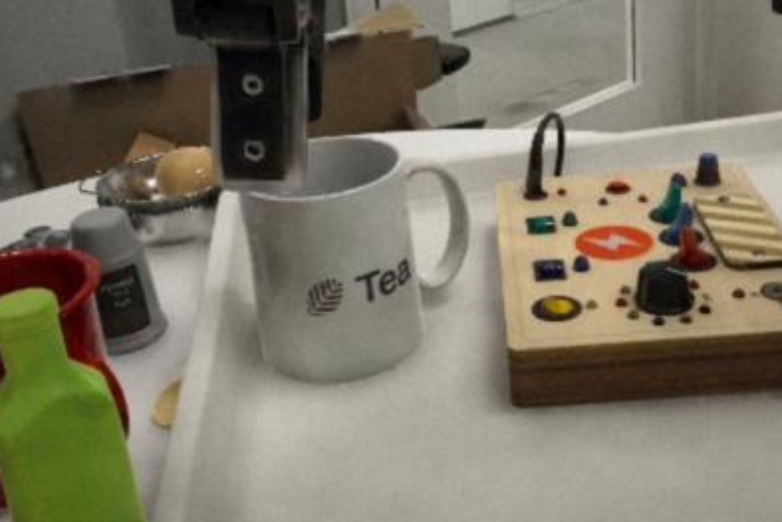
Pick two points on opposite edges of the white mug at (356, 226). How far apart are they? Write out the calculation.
Actual size ≈ 12.1 cm
Edges: (342, 136), (380, 372)
Size in the image = sqrt((380 - 342)^2 + (372 - 136)^2) = 239 px
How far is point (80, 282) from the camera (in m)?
0.44
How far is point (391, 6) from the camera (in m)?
1.22
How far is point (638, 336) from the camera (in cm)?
42.5
